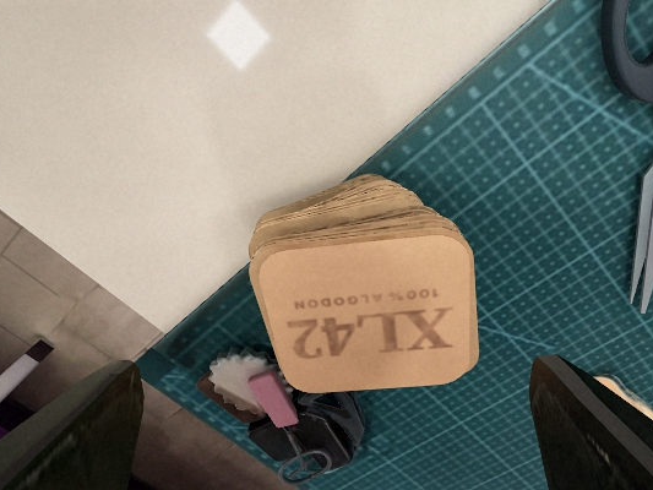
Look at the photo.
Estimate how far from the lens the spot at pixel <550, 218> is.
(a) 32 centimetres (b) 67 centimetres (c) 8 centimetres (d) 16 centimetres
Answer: (d) 16 centimetres
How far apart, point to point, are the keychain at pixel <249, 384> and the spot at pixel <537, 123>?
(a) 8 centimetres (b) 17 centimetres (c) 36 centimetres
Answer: (b) 17 centimetres
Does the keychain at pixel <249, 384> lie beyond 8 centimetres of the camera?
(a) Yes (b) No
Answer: (a) Yes
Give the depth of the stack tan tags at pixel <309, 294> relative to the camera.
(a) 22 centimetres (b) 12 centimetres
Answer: (b) 12 centimetres
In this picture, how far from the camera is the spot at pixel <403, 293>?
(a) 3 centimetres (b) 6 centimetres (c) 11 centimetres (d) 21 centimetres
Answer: (c) 11 centimetres
